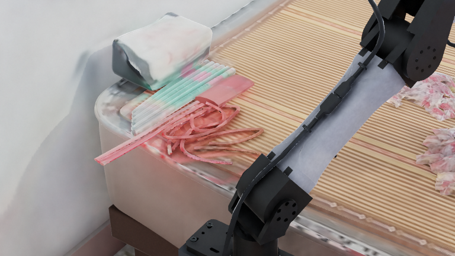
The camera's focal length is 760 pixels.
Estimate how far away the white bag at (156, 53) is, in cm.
150.6
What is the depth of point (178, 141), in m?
1.266
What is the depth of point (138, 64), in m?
1.375
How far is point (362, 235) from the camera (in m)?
1.104
